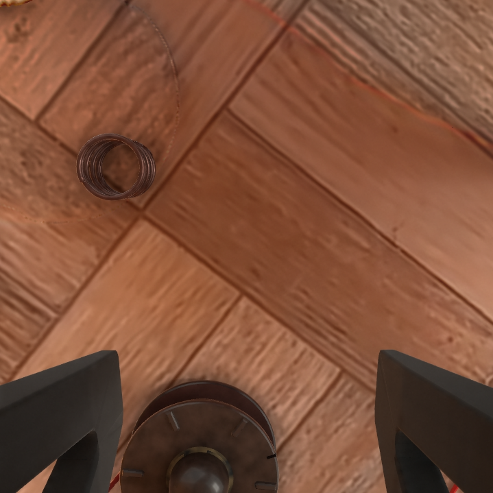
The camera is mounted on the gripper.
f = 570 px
From the jaws, how far left or right is the dark metal coil spring? No need to be exact. -> Left by 4 cm
Tell me the gap between the fingertips and point x=221, y=481. No need to be exact. -> Roughly 11 cm
Along the gripper's forward direction, how far do the fingertips have left to the dark metal coil spring? No need to be exact. -> Roughly 10 cm
In the approach direction, what's the distance between the fingertips and point x=175, y=316? No need to be exact. -> Roughly 11 cm
I need to know whether point x=458, y=95 is less than 8 cm from the hand's fingertips. -> No
Looking at the image, how far left or right of the fingertips is point x=175, y=316? No need to be exact. -> Left by 3 cm
Robot, how far up or down in your own frame do you need to shift to line up with the dark metal coil spring? No need to be exact. -> Up by 1 cm
